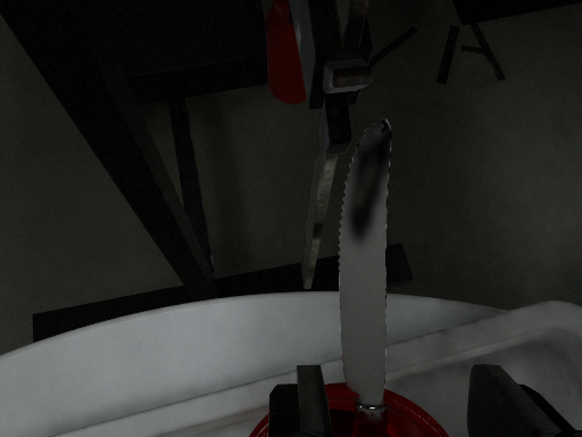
Quick check: how far is the surface at [240, 51] from the table knife @ [374, 171]? Tell me briefly.

The distance is about 0.836 metres.

Find the distance between the surface at [240, 51] and the camera. Tell me briefly.

I'd say 0.971 metres.

Can you tell how far the surface at [377, 417] is from the camera? Tell me briefly.

About 0.223 metres from the camera.

Please compare the surface at [247, 47] and the table knife @ [374, 171] and say which is nearer to the camera. Tell me briefly.

That would be the table knife @ [374, 171].

Say how far the surface at [51, 191] is from the surface at [30, 145]. Tell me briefly.

They're about 0.112 metres apart.

Looking at this photo, what's the depth of the surface at [30, 145]? Tell me briefly.

It's roughly 1.150 metres from the lens.

Find the real distance, not the image one, between the surface at [247, 47] and the surface at [61, 26]. Tell me briefly.

Around 0.723 metres.

Which lies at a shorter distance from the camera: the surface at [174, 167] or the surface at [61, 26]? Tell me briefly.

It's the surface at [61, 26].

